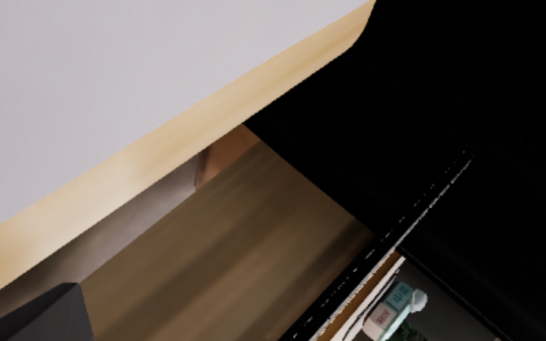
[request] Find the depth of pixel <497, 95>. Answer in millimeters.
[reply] 1769 millimeters.
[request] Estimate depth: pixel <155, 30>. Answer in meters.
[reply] 0.371 meters.
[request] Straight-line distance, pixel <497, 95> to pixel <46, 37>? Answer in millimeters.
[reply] 1620 millimeters.
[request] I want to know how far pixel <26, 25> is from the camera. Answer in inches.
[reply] 11.6 inches.
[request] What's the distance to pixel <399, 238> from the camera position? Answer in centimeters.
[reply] 134.8 centimeters.
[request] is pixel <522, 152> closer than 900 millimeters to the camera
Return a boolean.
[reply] False
